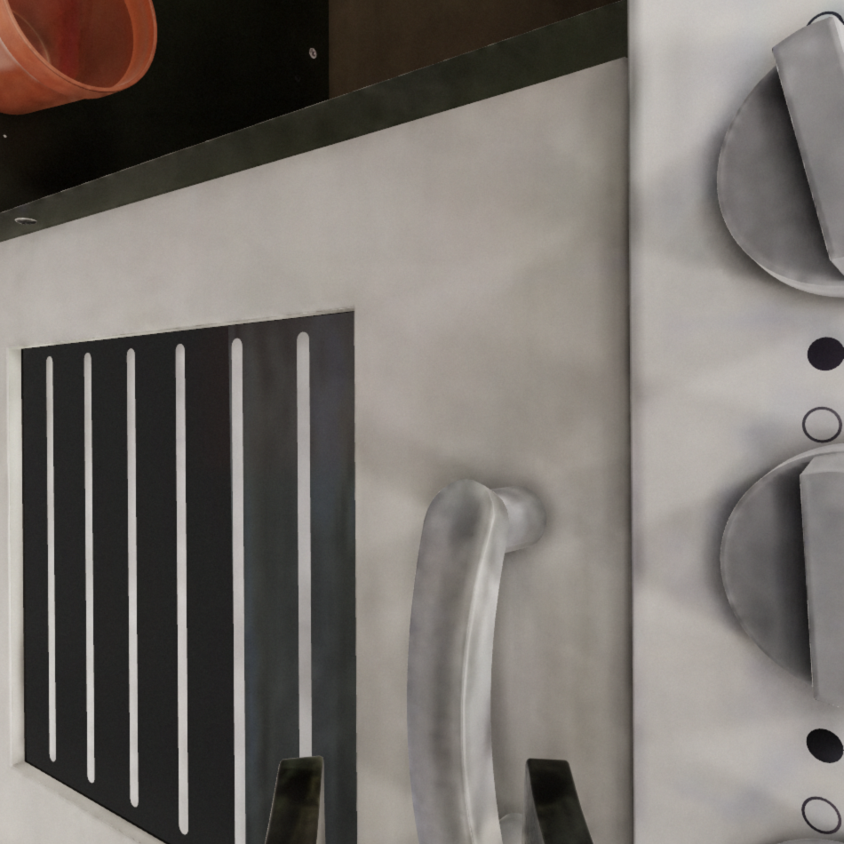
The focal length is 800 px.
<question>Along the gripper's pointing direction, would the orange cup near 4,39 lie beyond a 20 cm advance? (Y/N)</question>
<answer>Y</answer>
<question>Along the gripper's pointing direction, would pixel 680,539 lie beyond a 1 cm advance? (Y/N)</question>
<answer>Y</answer>
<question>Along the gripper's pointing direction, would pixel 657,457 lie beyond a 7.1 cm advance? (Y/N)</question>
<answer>N</answer>
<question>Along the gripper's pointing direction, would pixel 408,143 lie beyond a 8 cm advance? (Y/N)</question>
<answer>Y</answer>
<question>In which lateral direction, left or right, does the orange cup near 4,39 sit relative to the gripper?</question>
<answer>Looks like left.</answer>
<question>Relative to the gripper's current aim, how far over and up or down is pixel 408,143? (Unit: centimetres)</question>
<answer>0.0 cm to the left and 11.9 cm up.</answer>
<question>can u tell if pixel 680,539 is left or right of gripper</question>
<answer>Going by the photo, right.</answer>
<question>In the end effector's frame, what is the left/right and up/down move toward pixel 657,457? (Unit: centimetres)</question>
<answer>The gripper should go 5.0 cm to the right and 5.1 cm up.</answer>
